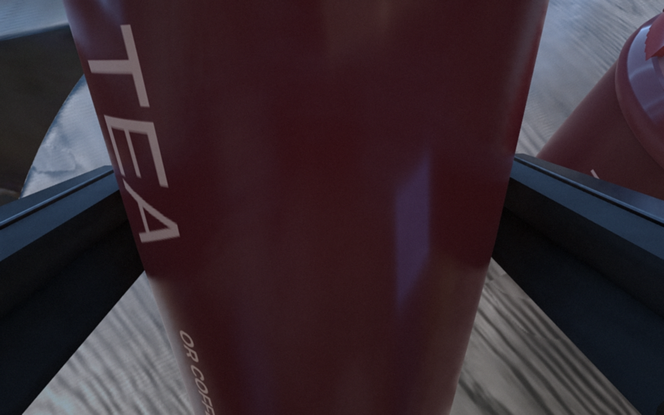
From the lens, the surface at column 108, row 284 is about 78 millimetres away.
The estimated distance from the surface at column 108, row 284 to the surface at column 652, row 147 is 165 millimetres.
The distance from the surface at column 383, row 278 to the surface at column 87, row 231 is 49 millimetres.
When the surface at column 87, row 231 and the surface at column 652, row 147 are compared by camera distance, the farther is the surface at column 652, row 147.
